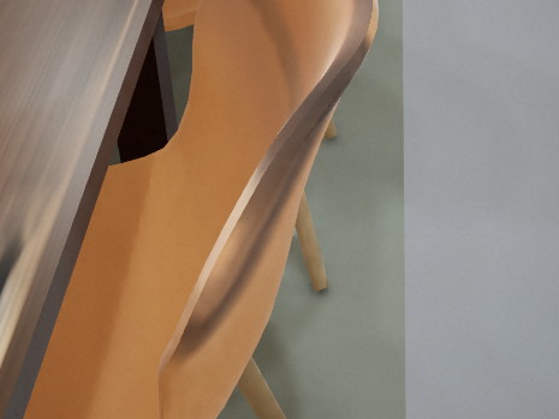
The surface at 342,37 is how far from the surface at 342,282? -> 0.98m
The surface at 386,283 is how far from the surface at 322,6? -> 0.91m
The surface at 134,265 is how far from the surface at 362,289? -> 0.67m
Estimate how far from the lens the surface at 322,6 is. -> 0.81m
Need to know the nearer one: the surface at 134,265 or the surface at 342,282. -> the surface at 134,265
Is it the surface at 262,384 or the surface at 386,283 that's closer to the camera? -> the surface at 262,384
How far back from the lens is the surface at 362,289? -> 1.66m
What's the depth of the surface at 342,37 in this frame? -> 0.72m
